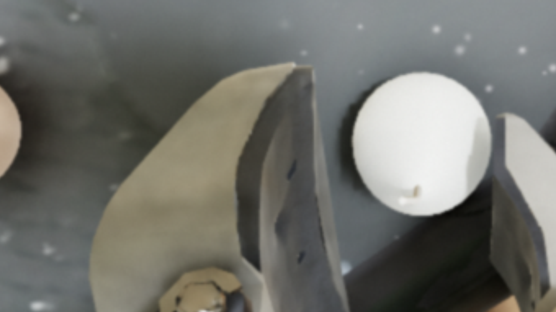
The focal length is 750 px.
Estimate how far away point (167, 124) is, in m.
0.149
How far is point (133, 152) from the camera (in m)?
0.151
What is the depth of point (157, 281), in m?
0.085
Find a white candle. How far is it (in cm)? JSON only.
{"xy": [429, 173], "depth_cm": 11.2}
